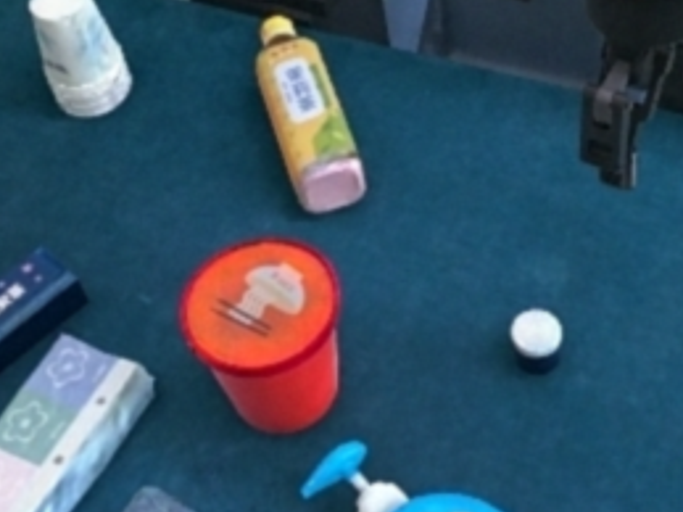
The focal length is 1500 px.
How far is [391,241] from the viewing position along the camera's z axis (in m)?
1.282

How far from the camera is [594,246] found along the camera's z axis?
1250 mm

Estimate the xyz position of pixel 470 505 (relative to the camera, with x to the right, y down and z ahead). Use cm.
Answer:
(9.1, 17.5, 105.6)

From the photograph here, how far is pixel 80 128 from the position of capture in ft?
4.622

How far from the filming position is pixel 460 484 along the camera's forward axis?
1.140 m

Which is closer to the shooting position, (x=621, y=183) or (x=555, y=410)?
(x=621, y=183)

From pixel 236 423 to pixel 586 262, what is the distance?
0.318 meters

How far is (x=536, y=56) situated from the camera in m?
1.541

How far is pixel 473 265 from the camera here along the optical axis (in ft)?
4.121

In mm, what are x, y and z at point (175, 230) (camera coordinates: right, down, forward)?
(-146, -22, 1321)

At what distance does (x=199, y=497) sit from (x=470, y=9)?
616mm

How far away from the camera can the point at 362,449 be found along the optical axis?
1120 millimetres

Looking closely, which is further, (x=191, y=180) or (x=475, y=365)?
(x=191, y=180)

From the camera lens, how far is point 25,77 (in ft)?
4.782

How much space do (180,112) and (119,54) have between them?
0.257 ft

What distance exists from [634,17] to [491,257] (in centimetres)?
47.7

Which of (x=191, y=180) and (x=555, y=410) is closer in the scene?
(x=555, y=410)
